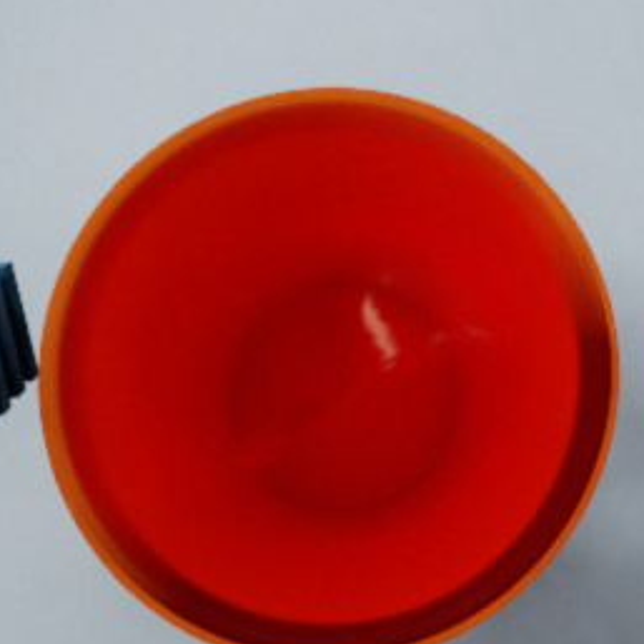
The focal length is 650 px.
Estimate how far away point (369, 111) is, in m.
0.088
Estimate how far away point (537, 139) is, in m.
0.172
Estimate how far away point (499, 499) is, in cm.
9.3
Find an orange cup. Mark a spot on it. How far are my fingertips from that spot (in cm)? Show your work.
Where the fingertips would meet: at (352, 295), depth ≈ 8.8 cm
Orange cup: at (334, 266), depth ≈ 14.2 cm
Ahead = object depth − fingertip depth = 14.2 − 8.8 = 5.4 cm
Right of the fingertips ≈ -0.6 cm
Down from the fingertips ≈ -0.4 cm
Straight-line distance = √(ahead² + right² + down²) = √(5.4² + (-0.6)² + (-0.4)²) = 5.4 cm
